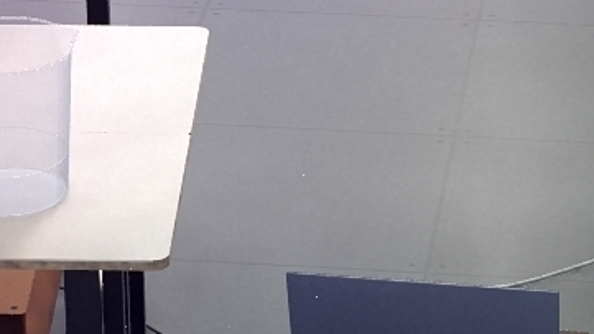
> Camera distance of point <7, 280> in feet? No need to be exact.
17
> Measure point <407, 283> to the clear tall container at <9, 139>, straight line. Use feet. No need to be exact.
2
> Does the clear tall container at <9, 139> lie beyond 24 feet of the camera? Return a boolean.
false
> How far away does point <298, 257> sit from the point where this was shot in feet? No need to be exact.
20
> Depth to point <101, 9>, please. Use feet. No need to be exact.
19
